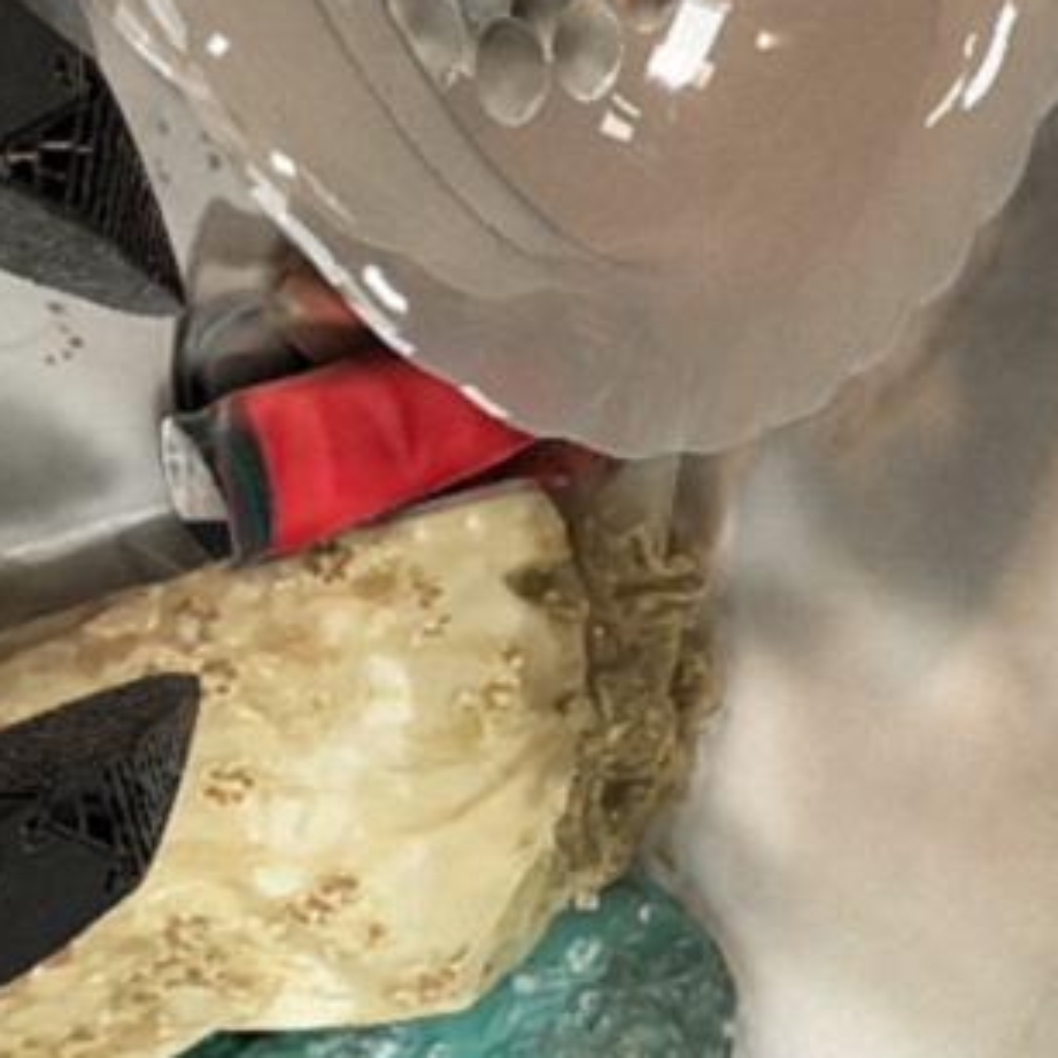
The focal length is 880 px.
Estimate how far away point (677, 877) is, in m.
0.492
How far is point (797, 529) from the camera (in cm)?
37.7
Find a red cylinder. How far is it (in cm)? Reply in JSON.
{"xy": [332, 460], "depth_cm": 23.5}
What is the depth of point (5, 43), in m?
0.113
